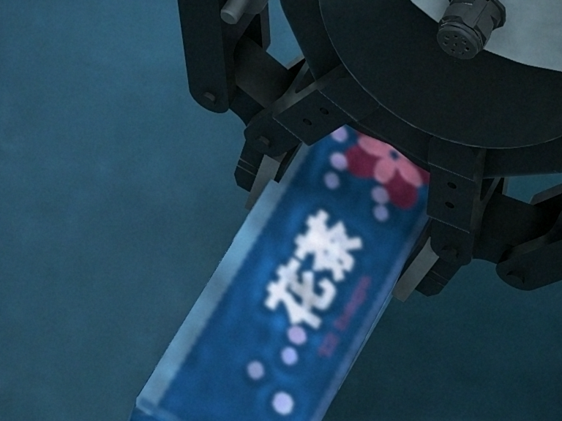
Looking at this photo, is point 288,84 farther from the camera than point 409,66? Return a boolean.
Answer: true
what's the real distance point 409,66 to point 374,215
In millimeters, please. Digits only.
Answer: 126
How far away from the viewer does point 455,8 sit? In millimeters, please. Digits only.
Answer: 315
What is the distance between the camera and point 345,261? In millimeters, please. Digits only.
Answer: 472
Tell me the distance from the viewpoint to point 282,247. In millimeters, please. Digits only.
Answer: 469
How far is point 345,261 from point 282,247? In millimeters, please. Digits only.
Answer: 18
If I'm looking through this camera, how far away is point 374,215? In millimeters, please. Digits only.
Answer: 480
